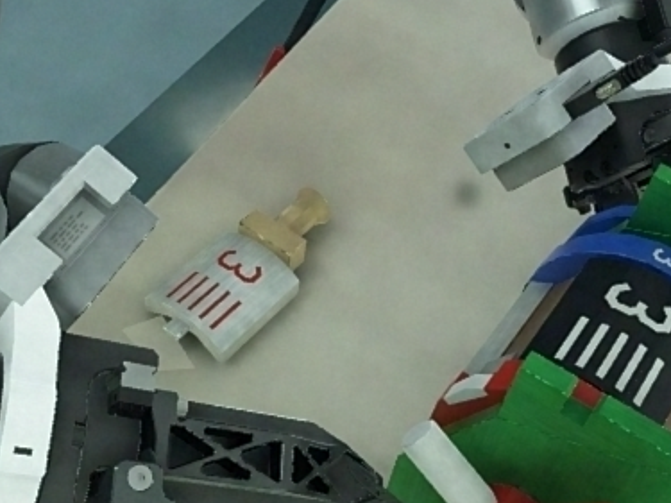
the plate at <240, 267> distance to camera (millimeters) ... 456
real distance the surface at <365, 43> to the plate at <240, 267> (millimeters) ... 233
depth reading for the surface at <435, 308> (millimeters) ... 478
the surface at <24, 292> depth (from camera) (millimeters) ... 235
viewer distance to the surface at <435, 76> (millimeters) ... 609
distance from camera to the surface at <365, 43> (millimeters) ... 624
